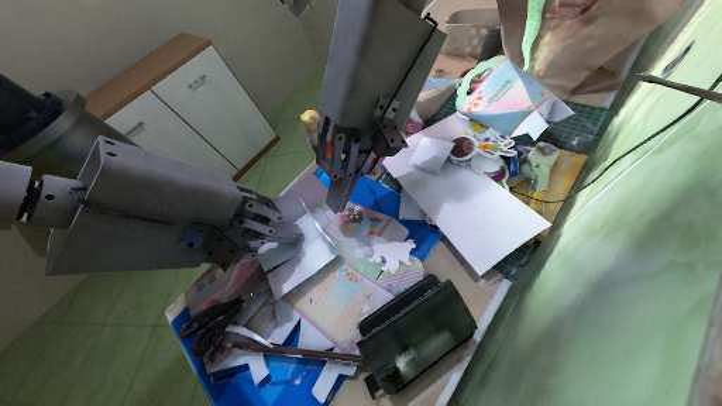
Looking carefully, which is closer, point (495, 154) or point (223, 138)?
point (495, 154)

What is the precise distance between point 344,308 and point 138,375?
190.2cm

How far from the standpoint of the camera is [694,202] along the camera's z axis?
3.78 inches

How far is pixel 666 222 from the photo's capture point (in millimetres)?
105

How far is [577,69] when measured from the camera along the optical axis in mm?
345

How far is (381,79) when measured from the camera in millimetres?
196

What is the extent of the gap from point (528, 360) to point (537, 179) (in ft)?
0.718

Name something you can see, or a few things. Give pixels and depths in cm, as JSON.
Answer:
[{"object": "long white paper sheet", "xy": [485, 216], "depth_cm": 27.5}, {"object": "black hole punch", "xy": [398, 336], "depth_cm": 19.7}, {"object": "pastel paper gift box", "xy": [516, 100], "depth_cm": 30.4}, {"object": "printed paper sheet", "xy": [363, 222], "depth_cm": 33.2}, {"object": "small open paper box", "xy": [303, 267], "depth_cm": 29.9}]

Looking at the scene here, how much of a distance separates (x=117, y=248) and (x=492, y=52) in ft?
1.823

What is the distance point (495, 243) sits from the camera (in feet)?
0.851

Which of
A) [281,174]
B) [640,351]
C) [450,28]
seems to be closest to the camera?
[640,351]

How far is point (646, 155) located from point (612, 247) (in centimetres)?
8.6

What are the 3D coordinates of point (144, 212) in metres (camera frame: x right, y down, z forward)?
(-0.159, 0.007, 0.169)

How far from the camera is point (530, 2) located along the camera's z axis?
33.1 cm

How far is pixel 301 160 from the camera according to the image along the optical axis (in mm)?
1956

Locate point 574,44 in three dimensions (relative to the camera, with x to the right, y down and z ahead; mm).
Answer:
(309, -229, 334)

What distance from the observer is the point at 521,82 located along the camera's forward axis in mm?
311

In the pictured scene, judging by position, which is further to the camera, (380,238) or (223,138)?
(223,138)
